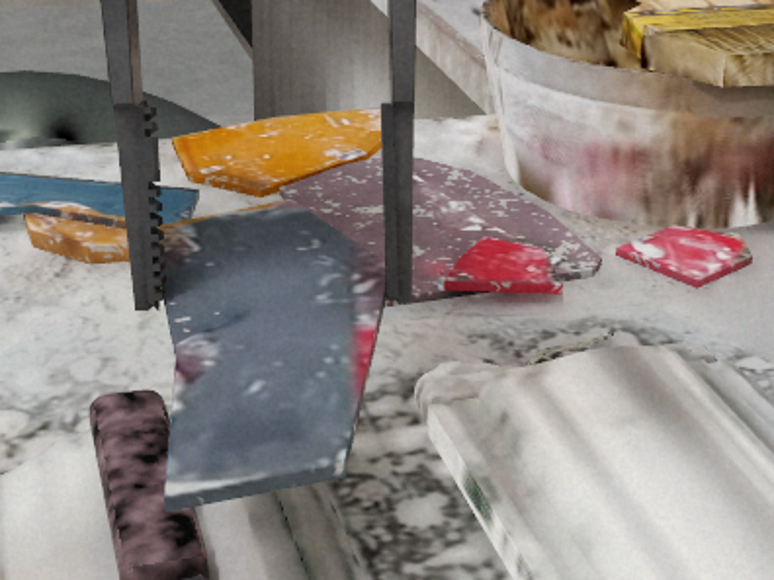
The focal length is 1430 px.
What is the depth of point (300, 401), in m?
0.346
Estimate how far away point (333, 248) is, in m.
0.429
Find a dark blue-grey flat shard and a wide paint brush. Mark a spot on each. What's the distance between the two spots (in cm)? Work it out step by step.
Dark blue-grey flat shard: pixel (249, 362), depth: about 36.3 cm
Wide paint brush: pixel (763, 49), depth: about 64.2 cm
Difference in the image plane: about 22.8 cm
Depth difference = 64.2 - 36.3 = 27.9 cm
Total distance = sqrt(difference in the image plane^2 + depth difference^2) = sqrt(22.8^2 + 27.9^2) = 36.0 cm
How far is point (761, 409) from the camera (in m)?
0.524
